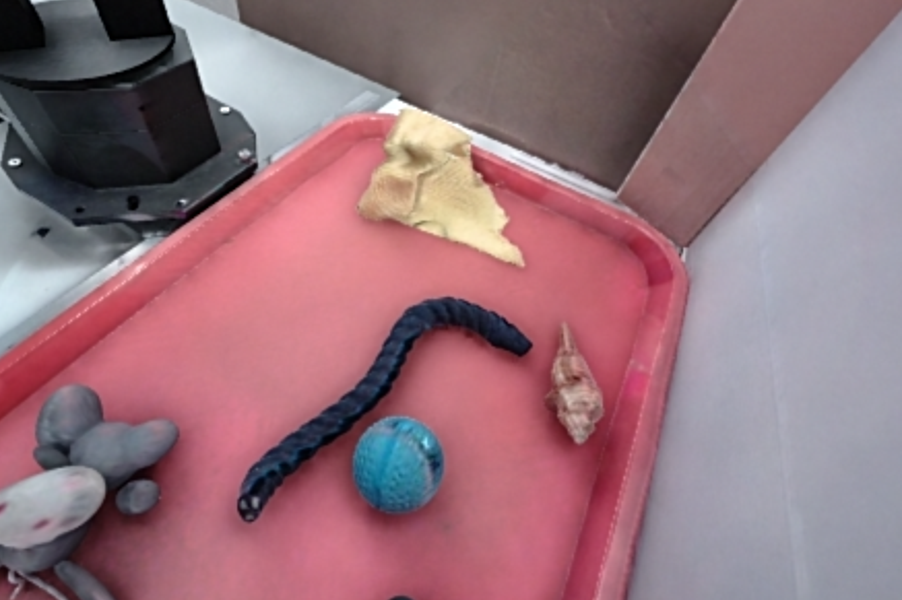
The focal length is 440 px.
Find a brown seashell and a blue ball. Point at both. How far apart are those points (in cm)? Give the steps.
Brown seashell: at (583, 392), depth ≈ 22.0 cm
Blue ball: at (380, 456), depth ≈ 18.4 cm
Difference across the image ≈ 10.1 cm
Depth difference = 22.0 - 18.4 = 3.6 cm
Distance = √(difference across the image² + depth difference²) = √(10.1² + 3.6²) = 10.7 cm
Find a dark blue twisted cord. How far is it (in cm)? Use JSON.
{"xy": [273, 469], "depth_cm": 19.2}
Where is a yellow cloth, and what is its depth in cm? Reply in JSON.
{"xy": [440, 180], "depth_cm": 32.8}
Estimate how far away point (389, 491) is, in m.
0.181
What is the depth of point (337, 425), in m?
0.214
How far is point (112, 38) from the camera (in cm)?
25.0
